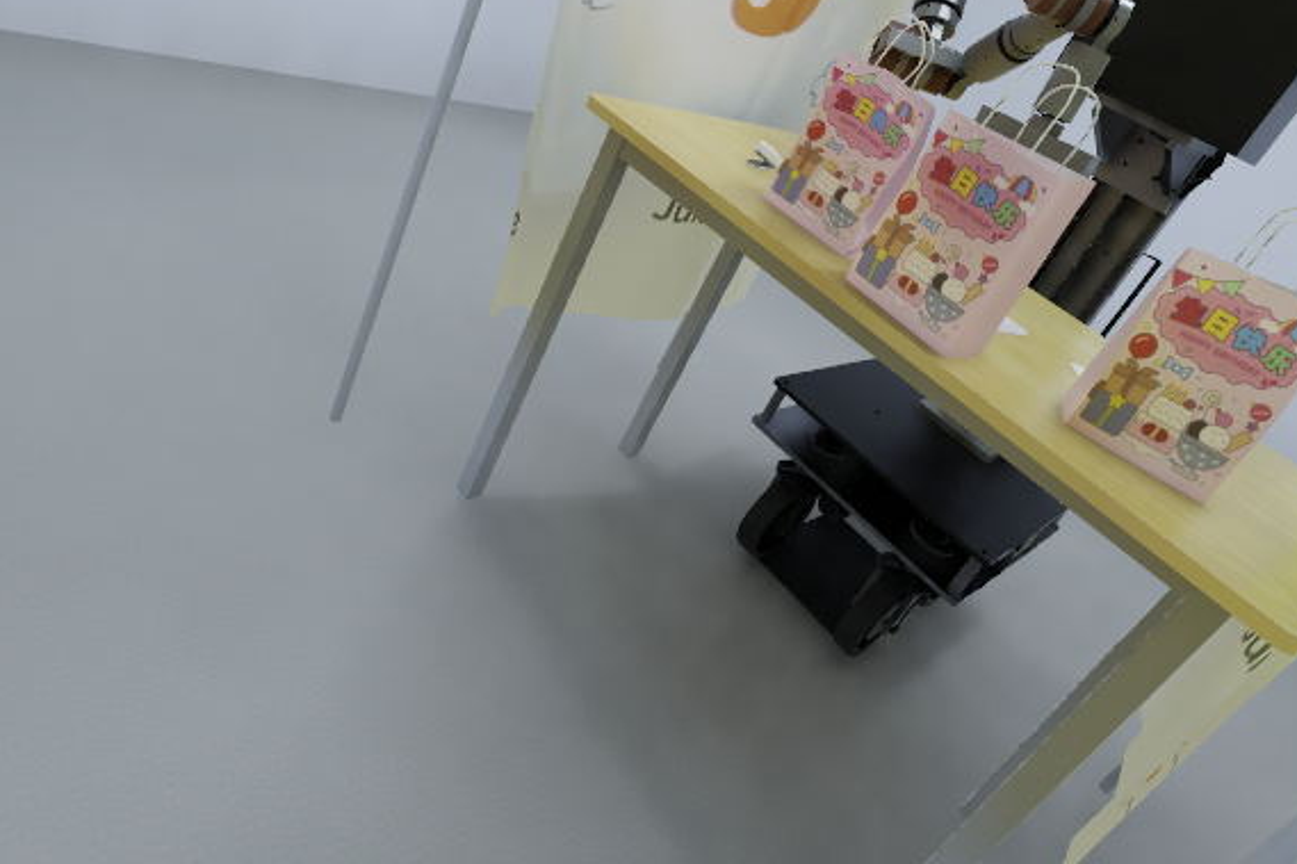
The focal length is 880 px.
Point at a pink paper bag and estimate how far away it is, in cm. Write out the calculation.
Location: (994, 192)
Edge pixels: (922, 155), (1055, 243)
Size in pixels = sqrt((1055 - 922)^2 + (243 - 155)^2) = 159 px
Real size: about 16.4 cm
Distance from the camera = focal length * real size / size in pixels = 880 * 16.4 / 159 = 90.8 cm
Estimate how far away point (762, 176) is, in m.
1.27
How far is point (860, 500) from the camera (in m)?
1.54
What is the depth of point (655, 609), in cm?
151.6
